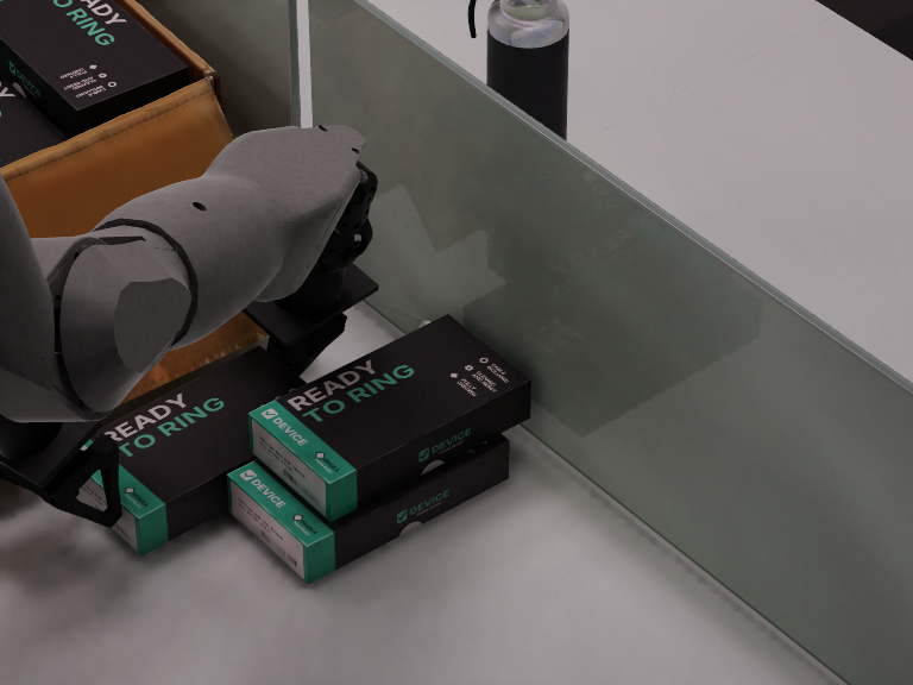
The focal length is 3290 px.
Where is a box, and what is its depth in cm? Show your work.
Location: (325, 422)
Edge pixels: (276, 474), (501, 356)
Size in pixels = √((501 - 276)² + (474 - 356)²) = 254 px
Actual size ≈ 20.4 cm
Distance from the camera = focal length · actual size / size in pixels = 3290 · 20.4 / 254 = 264.2 cm
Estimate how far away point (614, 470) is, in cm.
254.4
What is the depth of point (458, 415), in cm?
253.5
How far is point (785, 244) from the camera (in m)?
2.833
